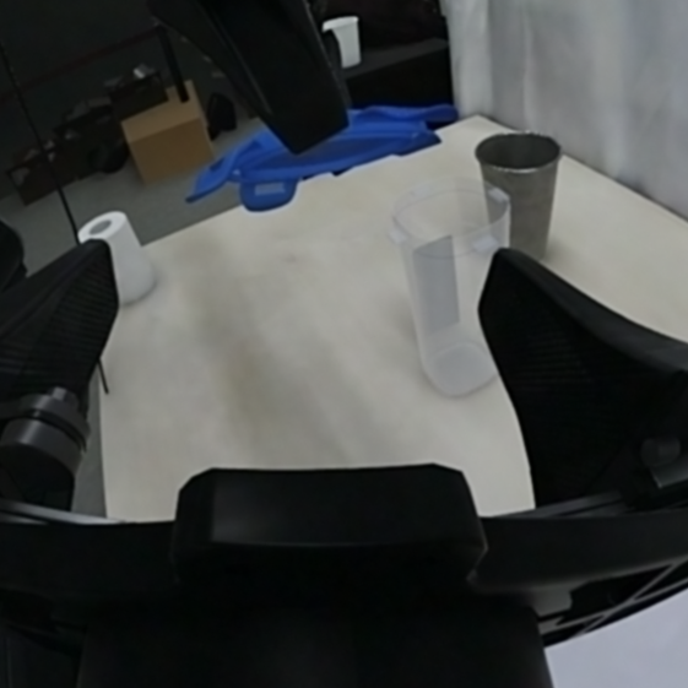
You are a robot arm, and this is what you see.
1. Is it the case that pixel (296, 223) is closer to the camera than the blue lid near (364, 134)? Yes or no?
no
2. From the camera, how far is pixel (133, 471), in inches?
I'd estimate 16.2 in.
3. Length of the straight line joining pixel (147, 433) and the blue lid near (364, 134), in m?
~0.377 m
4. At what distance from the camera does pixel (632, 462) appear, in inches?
Somewhere near 2.8 in.
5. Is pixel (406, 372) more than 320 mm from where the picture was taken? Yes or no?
yes
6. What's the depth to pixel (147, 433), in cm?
About 44.1 cm from the camera.
